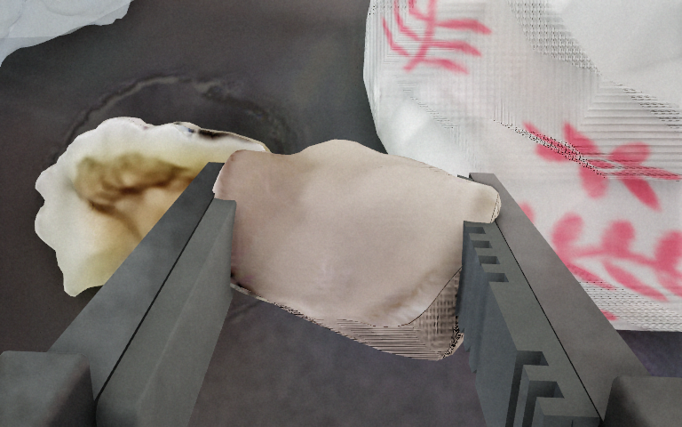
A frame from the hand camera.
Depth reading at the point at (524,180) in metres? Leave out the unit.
0.147

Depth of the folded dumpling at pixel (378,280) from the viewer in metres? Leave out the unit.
0.079

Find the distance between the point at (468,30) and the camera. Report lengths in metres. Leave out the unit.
0.130

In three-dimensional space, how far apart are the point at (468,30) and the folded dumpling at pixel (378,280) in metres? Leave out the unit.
0.071

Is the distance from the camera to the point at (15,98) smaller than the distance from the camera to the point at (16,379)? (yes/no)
no

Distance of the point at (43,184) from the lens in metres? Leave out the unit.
0.183

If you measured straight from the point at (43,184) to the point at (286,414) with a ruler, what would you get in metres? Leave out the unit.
0.092

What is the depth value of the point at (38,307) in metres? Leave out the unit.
0.186

